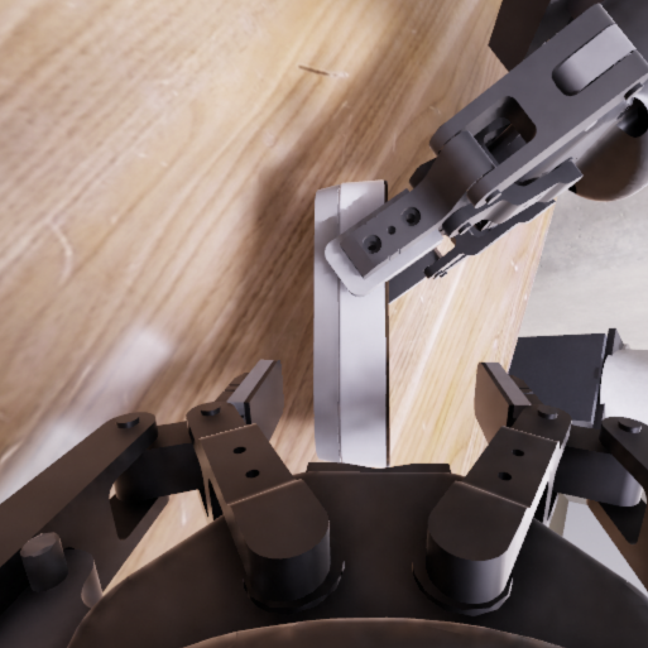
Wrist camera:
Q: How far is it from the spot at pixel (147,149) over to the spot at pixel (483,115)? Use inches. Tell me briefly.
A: Roughly 5.2 in.
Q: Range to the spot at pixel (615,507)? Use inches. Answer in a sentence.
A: Its depth is about 3.6 in.
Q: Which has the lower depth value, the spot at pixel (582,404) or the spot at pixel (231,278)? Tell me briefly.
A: The spot at pixel (231,278), I think.
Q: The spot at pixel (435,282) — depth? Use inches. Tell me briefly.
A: Somewhere near 11.5 in.
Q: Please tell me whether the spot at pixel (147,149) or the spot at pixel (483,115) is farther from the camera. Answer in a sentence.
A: It's the spot at pixel (147,149).
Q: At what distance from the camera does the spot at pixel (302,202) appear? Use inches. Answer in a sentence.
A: It's 8.9 in away.
